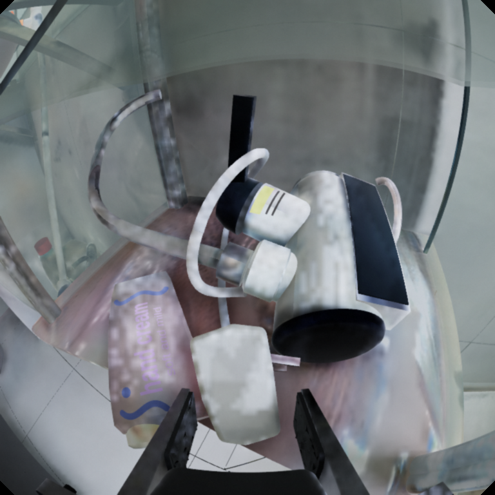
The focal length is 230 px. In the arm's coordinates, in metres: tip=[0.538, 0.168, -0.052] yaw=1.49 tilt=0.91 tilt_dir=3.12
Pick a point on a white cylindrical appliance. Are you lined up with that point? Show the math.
White cylindrical appliance: at (333, 237)
Going straight down, the gripper lands at: (248, 419)
Error right in the picture ~ 0.053 m
Error up in the picture ~ 0.078 m
Picture right, in the arm's axes = (cos(yaw), sin(yaw)) = (cos(1.49), sin(1.49)) = (0.081, 0.997)
Picture up, in the arm's axes = (-sin(yaw), cos(yaw)) = (-0.997, 0.081)
Move = error right * picture right + error up * picture up = 0.053 * (0.081, 0.997) + 0.078 * (-0.997, 0.081) = (-0.073, 0.059) m
New position = tip + move = (0.538, 0.168) + (-0.073, 0.059) = (0.465, 0.227) m
Length of the move = sqrt((-0.073)**2 + 0.059**2) = 0.094 m
Lined up (within 0.02 m)? 0.094 >= 0.02, so no
